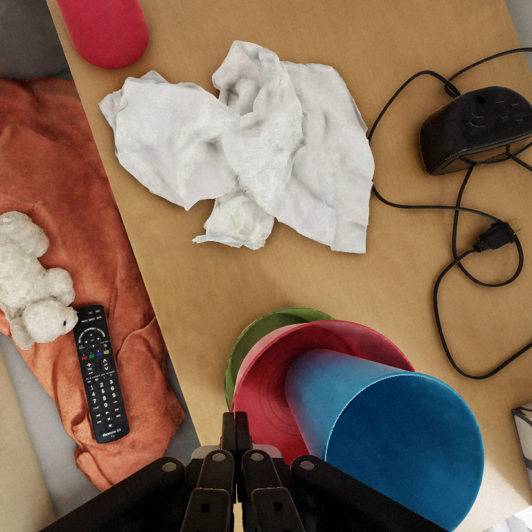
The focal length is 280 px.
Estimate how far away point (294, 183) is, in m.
0.28
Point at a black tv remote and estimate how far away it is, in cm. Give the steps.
Pixel: (100, 355)
Edge pixels: (85, 306), (114, 441)
Size in pixels = √((114 - 85)² + (441 - 306)²) = 138 px
Real size ≈ 21.5 cm
Depth = focal length × real size / size in pixels = 280 × 21.5 / 138 = 43.6 cm
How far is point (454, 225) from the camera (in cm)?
29.4
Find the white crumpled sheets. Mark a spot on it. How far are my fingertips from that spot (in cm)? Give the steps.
Where the fingertips would meet: pixel (235, 429), depth ≈ 15.5 cm
White crumpled sheets: pixel (321, 139), depth ≈ 28.3 cm
Forward = object depth - fingertip depth = 28.3 - 15.5 = 12.8 cm
Right of the fingertips ≈ 9.0 cm
Down from the fingertips ≈ -21.7 cm
Distance = √(forward² + right² + down²) = √(12.8² + 9.0² + (-21.7)²) = 26.8 cm
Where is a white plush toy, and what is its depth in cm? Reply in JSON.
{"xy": [15, 275], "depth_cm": 36.7}
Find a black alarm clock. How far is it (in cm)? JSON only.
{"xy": [476, 130], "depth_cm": 26.2}
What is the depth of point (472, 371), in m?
0.30
